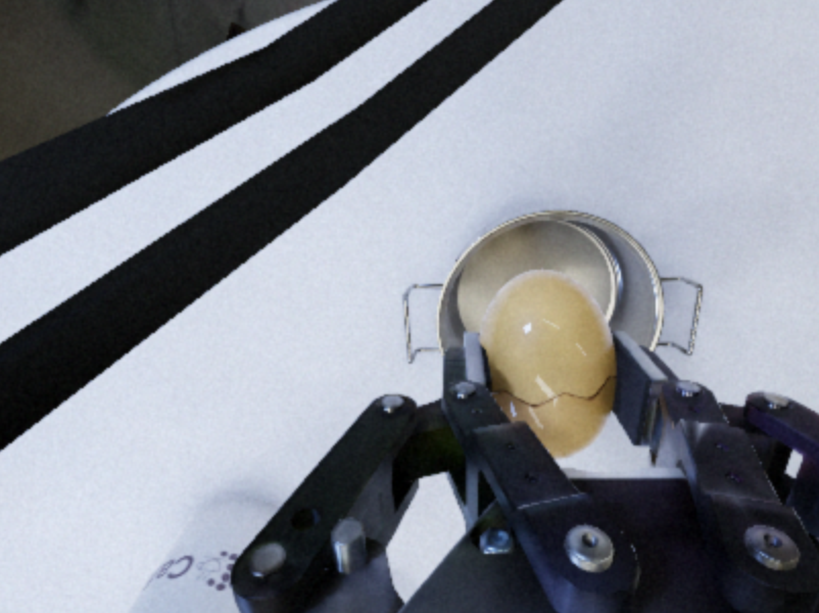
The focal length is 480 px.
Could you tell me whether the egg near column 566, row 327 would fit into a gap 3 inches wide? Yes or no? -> Yes
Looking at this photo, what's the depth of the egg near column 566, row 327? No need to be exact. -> 5 inches
